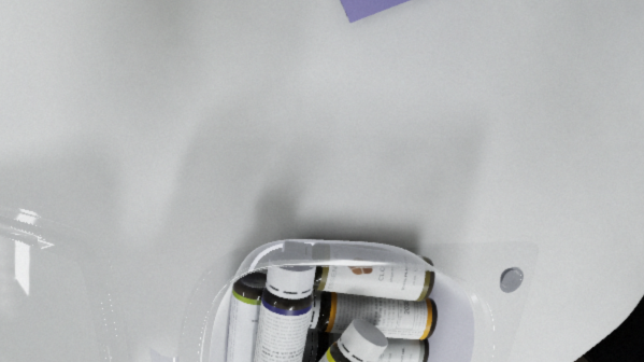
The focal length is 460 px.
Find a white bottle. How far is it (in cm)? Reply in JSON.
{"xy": [289, 334], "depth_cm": 20.0}
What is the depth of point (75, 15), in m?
0.208
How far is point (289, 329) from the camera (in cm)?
19.9
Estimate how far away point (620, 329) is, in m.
0.396
